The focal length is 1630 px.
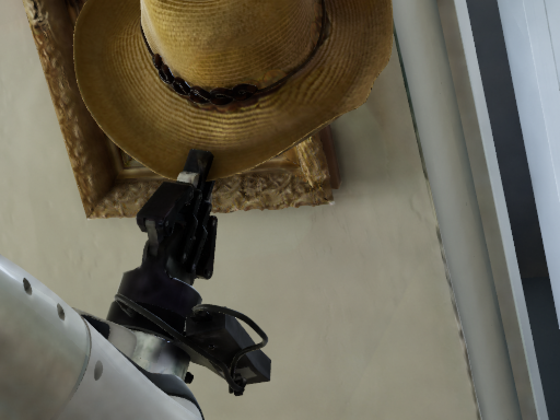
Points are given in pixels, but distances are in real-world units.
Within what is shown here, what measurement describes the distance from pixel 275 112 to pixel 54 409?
0.582 metres

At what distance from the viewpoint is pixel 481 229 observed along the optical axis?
2.053 m

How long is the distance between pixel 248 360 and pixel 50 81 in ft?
1.911

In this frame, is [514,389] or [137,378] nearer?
[137,378]

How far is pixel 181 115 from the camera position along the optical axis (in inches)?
58.85

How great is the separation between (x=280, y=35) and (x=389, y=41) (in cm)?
10.5

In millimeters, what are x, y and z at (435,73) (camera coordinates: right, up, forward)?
(183, 160, 1913)

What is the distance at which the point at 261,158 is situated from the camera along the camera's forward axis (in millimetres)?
1460

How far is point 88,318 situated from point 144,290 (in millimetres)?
60

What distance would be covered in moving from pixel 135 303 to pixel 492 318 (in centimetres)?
83.7

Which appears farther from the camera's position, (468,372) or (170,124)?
(468,372)

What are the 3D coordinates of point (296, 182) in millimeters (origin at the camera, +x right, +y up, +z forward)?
(19, 31, 1826)

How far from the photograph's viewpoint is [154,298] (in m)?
1.393

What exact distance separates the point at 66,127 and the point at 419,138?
40.4 centimetres

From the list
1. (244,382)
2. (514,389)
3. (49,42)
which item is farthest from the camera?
(514,389)

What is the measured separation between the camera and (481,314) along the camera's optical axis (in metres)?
2.015

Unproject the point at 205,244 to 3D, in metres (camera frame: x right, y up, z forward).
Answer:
(-0.068, -0.031, 1.488)

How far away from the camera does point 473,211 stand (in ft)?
6.626

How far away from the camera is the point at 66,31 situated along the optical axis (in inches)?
71.87

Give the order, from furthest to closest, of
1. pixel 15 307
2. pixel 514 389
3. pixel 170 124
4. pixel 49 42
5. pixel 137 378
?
pixel 514 389 > pixel 49 42 > pixel 170 124 > pixel 137 378 > pixel 15 307

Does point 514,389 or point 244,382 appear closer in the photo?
point 244,382

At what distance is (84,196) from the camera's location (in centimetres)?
190.7

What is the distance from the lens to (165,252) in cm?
140.6
